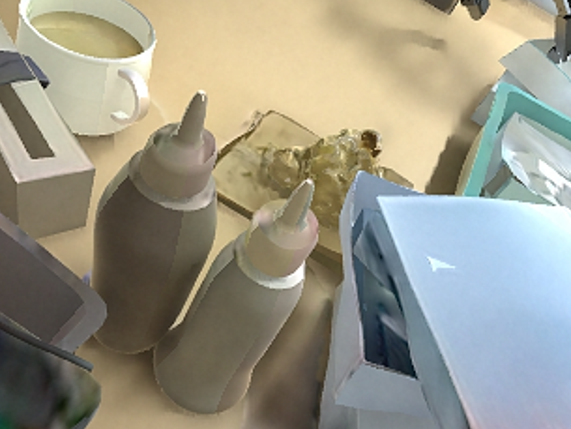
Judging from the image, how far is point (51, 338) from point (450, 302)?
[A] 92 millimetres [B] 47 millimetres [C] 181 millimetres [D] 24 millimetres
[C]
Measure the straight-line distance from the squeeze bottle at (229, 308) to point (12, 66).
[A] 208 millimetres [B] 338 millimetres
[A]
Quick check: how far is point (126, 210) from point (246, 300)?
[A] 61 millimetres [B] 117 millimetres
[A]
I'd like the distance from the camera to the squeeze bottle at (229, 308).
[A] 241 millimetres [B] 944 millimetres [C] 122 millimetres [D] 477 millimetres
[A]
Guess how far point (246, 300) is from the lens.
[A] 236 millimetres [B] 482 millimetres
[A]
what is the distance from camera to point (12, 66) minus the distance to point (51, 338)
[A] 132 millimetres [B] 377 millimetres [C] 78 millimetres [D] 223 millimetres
[C]
